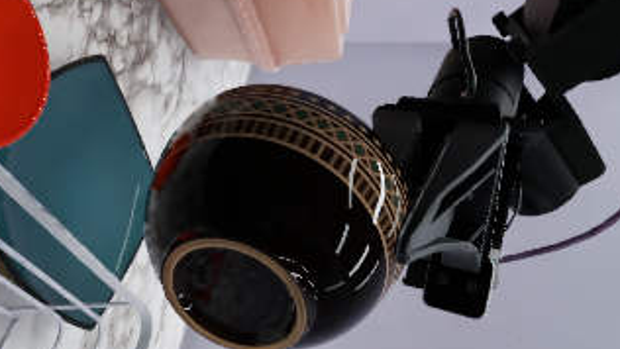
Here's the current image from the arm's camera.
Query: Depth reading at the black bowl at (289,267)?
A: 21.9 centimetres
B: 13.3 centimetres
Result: B
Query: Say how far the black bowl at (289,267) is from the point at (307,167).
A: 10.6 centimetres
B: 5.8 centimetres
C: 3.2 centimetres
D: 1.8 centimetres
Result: C
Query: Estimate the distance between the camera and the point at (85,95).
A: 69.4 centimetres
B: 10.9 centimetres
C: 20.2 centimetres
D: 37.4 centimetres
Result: D
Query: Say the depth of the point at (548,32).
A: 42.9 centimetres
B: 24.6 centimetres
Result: B
